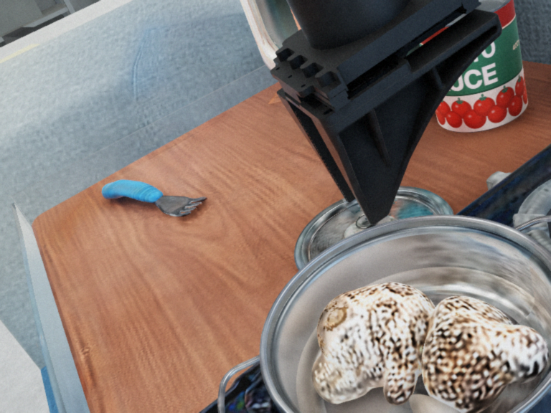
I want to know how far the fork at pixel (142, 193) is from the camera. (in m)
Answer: 0.500
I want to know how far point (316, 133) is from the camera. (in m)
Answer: 0.339
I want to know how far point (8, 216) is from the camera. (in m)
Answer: 0.649
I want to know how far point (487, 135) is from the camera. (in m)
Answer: 0.411
